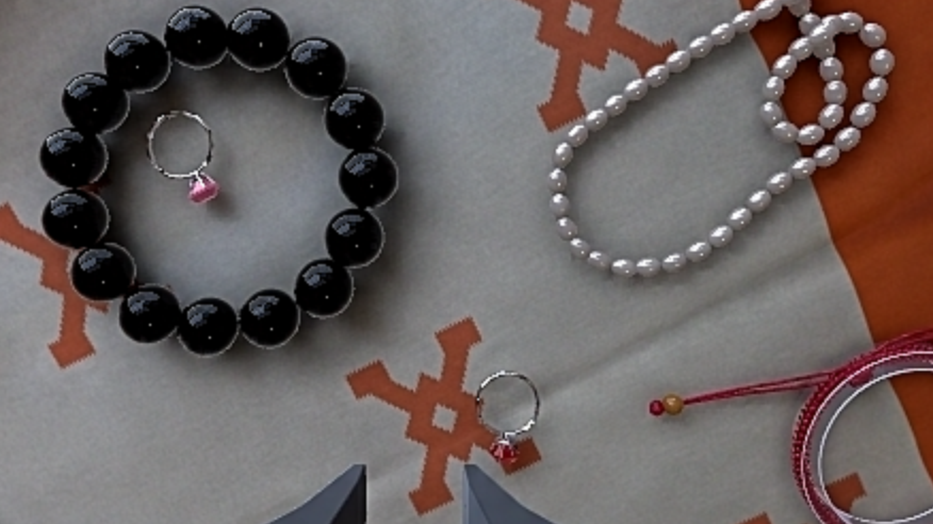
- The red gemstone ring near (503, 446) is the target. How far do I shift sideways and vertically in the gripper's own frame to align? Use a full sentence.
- It's 2.4 cm right and 1.4 cm down in the gripper's frame.
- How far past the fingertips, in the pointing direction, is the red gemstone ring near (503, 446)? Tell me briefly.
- 4.0 cm along the approach axis.
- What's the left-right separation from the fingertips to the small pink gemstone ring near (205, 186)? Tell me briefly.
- Around 5.5 cm left.
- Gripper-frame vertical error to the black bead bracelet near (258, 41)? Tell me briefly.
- Around 9.6 cm up, I think.
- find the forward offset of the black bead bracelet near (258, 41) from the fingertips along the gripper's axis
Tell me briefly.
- Looks like 3.3 cm.
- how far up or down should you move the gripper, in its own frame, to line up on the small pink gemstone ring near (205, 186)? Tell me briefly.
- Offset is 5.9 cm up.
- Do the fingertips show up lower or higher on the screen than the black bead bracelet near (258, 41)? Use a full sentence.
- The fingertips are lower in the photo.
